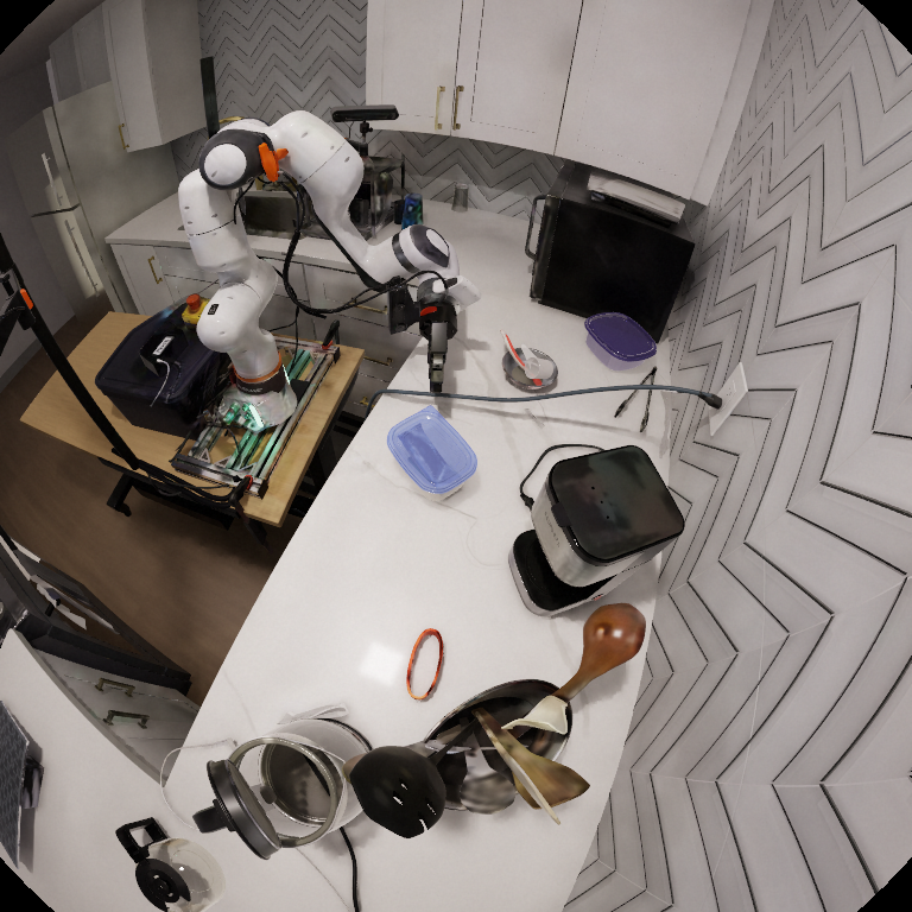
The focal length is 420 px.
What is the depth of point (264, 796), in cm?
36.7
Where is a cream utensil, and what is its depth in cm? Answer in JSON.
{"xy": [555, 709], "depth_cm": 41.1}
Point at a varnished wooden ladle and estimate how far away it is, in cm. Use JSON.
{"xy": [605, 627], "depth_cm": 40.9}
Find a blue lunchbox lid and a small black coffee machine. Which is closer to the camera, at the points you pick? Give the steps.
Blue lunchbox lid: pixel (438, 462), depth ≈ 70.3 cm
Small black coffee machine: pixel (624, 498), depth ≈ 46.9 cm
Compare the depths: 46.9 < 70.3
Closer to the camera: small black coffee machine
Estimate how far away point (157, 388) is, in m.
0.825
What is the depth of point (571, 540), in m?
0.440
